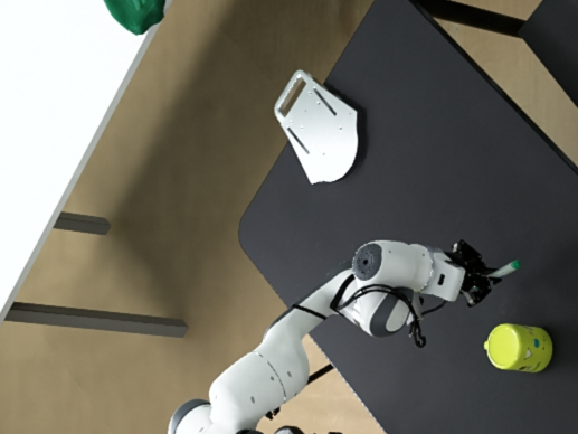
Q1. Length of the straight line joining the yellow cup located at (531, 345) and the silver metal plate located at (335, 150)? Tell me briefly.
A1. 73 centimetres or so.

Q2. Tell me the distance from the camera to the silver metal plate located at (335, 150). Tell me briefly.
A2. It's roughly 446 centimetres from the lens.

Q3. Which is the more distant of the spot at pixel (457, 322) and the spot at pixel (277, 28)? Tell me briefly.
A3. Farther: the spot at pixel (277, 28)

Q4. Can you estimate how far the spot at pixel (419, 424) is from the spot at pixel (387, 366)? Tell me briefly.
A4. I get 15 centimetres.

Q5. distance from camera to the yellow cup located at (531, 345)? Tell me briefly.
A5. Approximately 395 centimetres.

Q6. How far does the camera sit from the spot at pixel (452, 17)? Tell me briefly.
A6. Its depth is about 451 centimetres.

